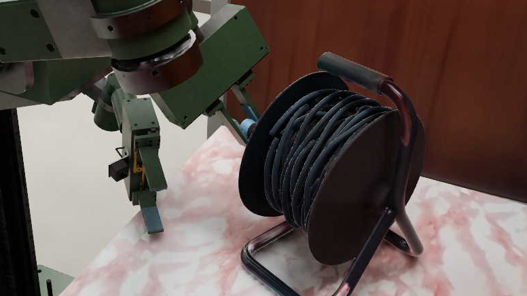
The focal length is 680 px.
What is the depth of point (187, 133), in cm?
274.7
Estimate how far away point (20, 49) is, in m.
0.490
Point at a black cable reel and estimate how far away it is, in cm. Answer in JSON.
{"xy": [350, 199], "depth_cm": 84.5}
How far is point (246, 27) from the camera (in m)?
0.846
